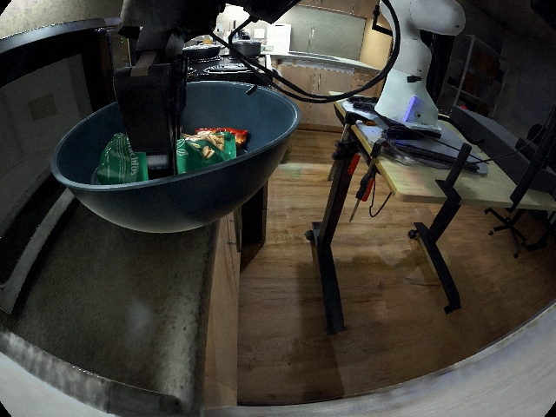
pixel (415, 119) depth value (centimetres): 54.1
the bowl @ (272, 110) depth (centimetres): 30.9
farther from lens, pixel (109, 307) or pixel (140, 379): pixel (109, 307)
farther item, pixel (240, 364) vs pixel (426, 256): pixel (426, 256)
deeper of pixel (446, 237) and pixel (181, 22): pixel (446, 237)
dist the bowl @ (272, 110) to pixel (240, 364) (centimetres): 98.5
